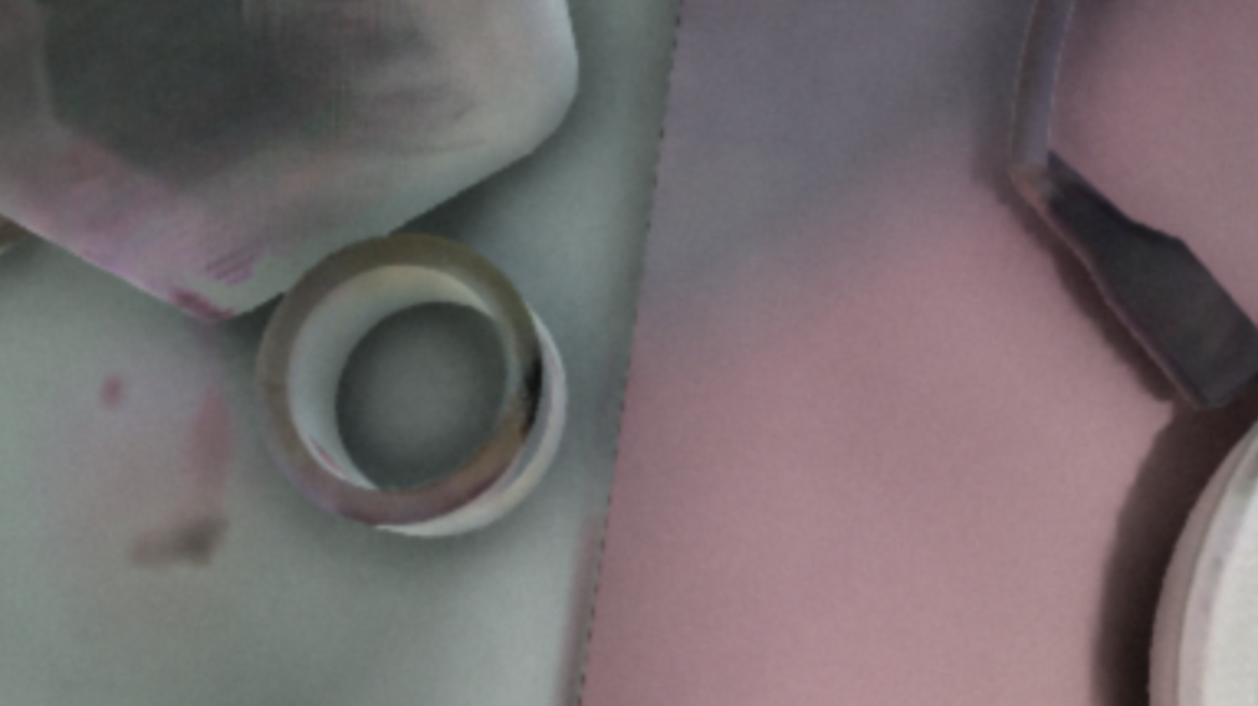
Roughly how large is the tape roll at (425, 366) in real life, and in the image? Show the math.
Actual span ≈ 3.8 cm
Edges: (259, 344), (564, 420)
Span in pixels = √((564 − 259)² + (420 − 344)²) = 314 px
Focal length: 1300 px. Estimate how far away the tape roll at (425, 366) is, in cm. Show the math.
Depth = focal length × actual span / span in pixels = 1300 × 3.8 / 314 = 15.7 cm
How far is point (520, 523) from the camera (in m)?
0.16
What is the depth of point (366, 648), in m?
0.16
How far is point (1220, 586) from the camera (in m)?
0.12
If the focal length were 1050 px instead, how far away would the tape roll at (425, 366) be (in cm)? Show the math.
Depth = focal length × actual span / span in pixels = 1050 × 3.8 / 314 = 12.7 cm
